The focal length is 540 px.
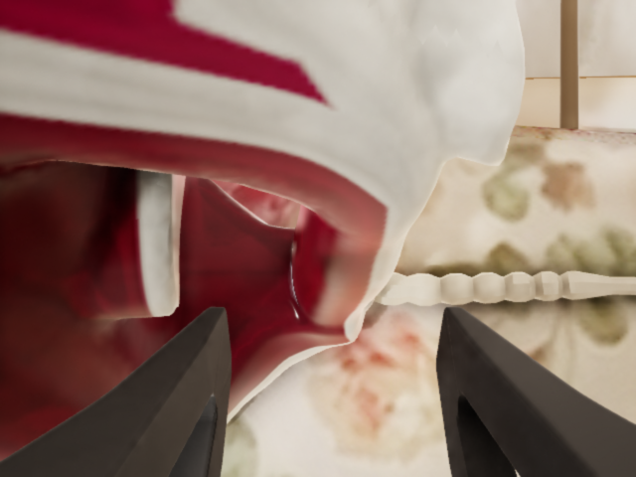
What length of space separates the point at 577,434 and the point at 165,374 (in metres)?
0.04

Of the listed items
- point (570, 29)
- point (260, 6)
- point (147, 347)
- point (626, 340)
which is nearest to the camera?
point (260, 6)

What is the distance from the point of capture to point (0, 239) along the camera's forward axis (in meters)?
0.07

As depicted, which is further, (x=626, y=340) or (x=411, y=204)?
(x=626, y=340)

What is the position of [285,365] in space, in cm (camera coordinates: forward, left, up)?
(19.2, 1.2, -4.5)

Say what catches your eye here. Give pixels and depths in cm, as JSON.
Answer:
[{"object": "slender beige rod", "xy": [582, 284], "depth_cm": 18.1}]

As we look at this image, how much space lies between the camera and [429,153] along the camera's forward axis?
7.5cm

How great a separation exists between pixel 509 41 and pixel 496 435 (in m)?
0.05

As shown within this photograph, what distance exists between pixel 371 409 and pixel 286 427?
0.03 metres

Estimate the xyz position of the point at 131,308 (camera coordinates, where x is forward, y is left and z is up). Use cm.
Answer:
(10.3, 3.6, -1.3)

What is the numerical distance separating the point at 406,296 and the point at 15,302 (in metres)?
0.13

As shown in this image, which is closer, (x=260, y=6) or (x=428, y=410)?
(x=260, y=6)

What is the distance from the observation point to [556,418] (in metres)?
0.05

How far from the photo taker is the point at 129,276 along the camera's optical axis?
9.5 cm

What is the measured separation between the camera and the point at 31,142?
54mm

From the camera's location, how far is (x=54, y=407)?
4.24 inches

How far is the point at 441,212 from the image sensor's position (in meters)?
0.21

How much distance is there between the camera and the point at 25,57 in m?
0.05
